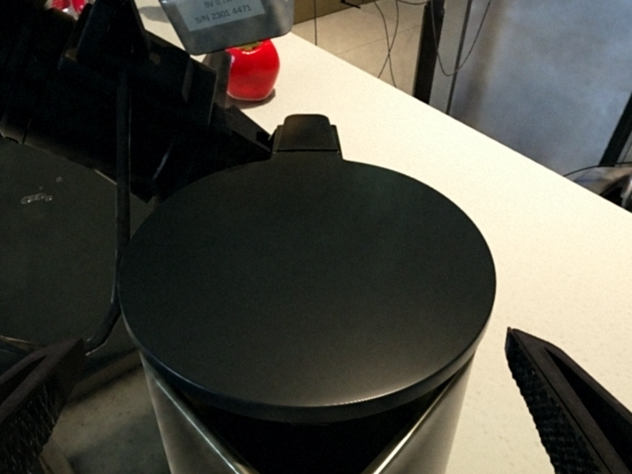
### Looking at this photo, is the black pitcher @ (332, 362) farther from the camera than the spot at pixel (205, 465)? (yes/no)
no

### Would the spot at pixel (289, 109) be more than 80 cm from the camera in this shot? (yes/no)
no

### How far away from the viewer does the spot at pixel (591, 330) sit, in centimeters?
Depth: 37.4 cm.

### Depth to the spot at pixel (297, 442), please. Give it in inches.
I'd estimate 11.3 in.

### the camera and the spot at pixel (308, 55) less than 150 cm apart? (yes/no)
yes

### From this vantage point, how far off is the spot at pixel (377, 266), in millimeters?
154 mm or so.

